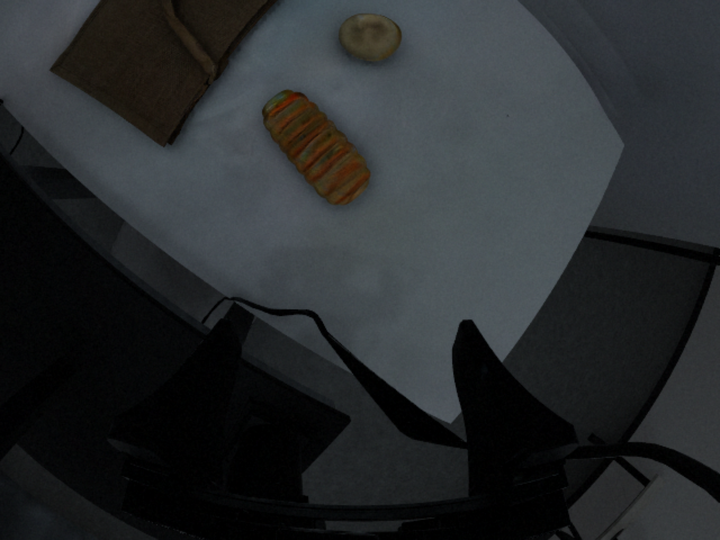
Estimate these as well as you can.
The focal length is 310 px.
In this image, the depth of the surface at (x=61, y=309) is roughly 25 centimetres.
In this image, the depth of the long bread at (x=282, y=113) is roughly 30 centimetres.
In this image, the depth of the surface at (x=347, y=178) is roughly 33 centimetres.
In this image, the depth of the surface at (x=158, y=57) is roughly 27 centimetres.
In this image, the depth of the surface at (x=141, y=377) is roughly 28 centimetres.
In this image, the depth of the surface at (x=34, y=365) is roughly 25 centimetres.
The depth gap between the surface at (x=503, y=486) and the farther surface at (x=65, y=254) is 17 centimetres.
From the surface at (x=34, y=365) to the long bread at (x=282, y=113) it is 48 centimetres.
